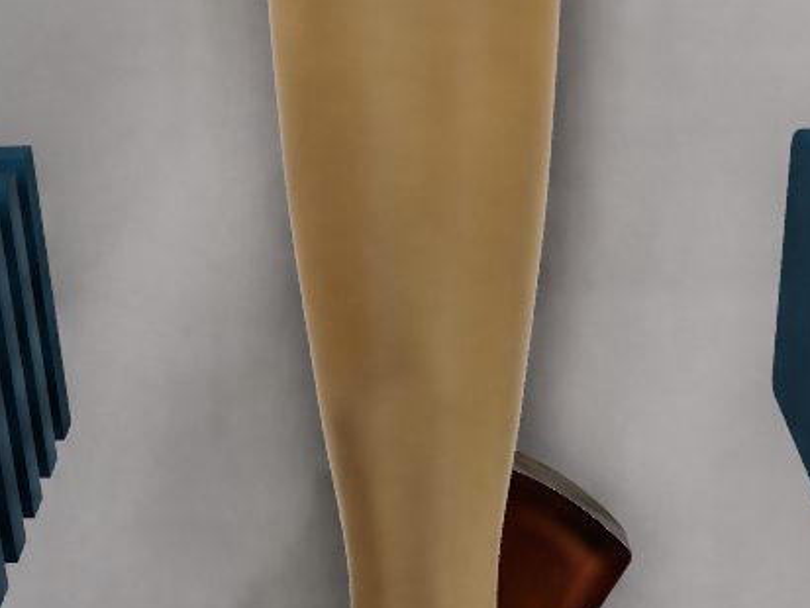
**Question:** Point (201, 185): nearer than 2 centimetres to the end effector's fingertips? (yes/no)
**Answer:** no

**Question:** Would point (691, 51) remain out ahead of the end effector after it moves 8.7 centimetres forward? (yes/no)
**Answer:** no

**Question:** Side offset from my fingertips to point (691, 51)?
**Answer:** right by 2.2 centimetres

